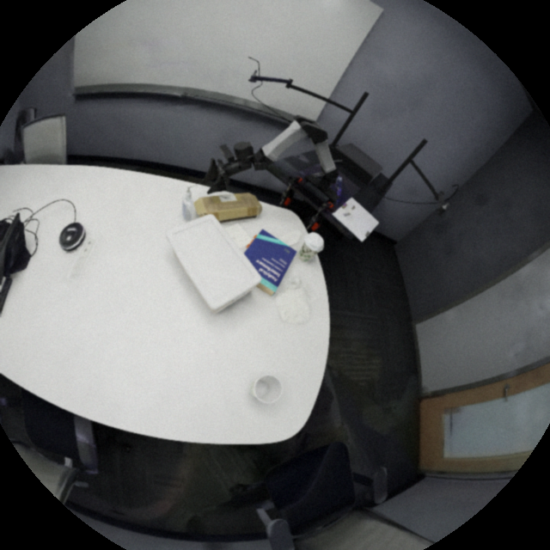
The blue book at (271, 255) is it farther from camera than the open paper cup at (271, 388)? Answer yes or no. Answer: Yes
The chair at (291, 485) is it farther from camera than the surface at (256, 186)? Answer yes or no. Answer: No
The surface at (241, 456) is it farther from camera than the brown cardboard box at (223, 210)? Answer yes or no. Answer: Yes
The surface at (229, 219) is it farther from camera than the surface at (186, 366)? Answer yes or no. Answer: Yes
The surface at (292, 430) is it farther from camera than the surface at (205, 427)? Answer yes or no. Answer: Yes
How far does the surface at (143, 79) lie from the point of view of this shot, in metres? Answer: 1.007 metres
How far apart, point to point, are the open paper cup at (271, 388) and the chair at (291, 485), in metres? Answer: 0.572 metres
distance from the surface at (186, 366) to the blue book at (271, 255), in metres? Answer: 0.533 metres
